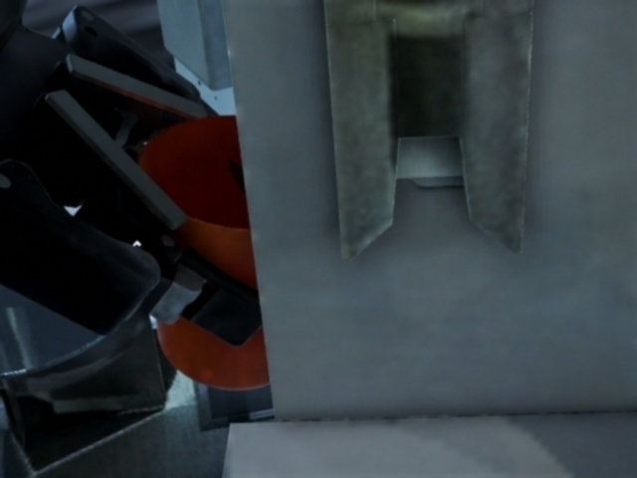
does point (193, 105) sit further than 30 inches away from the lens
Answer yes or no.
no

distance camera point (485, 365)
Somewhere near 11.4 inches.

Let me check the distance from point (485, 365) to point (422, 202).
My estimate is 2.3 inches.

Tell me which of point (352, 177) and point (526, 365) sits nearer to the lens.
That's point (352, 177).

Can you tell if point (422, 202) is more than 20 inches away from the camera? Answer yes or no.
no

